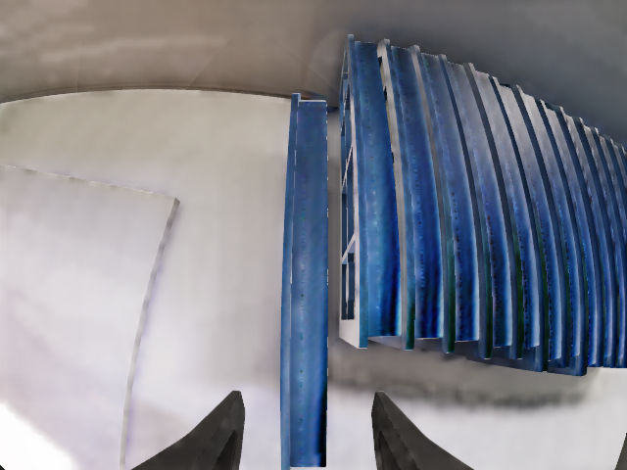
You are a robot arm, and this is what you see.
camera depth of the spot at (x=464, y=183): 13.7 centimeters
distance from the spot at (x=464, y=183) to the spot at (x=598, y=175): 12.9 centimeters
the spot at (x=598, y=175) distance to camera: 13.9 centimeters
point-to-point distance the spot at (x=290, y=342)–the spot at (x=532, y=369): 12.8 centimeters
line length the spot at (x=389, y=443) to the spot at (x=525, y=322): 9.7 centimeters
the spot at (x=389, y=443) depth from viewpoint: 7.1 centimeters
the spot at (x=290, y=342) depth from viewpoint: 11.5 centimeters
